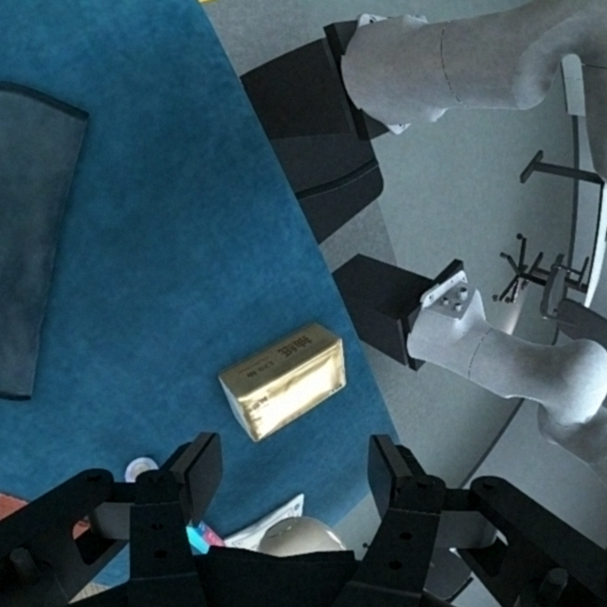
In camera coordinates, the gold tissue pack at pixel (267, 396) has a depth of 0.397 m.
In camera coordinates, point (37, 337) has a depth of 0.266 m.
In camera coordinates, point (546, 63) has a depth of 0.195 m.
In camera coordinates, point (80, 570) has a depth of 0.054 m.
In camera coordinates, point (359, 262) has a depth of 0.827 m.
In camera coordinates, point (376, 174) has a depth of 1.096 m.
